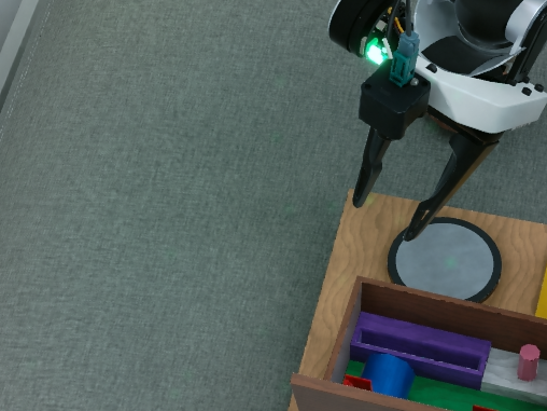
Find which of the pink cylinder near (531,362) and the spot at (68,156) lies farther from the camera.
The spot at (68,156).
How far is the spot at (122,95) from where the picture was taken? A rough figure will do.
1.6 meters.
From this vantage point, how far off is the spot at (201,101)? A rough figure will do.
1.6 meters.
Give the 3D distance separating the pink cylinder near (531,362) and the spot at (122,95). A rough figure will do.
0.5 meters.
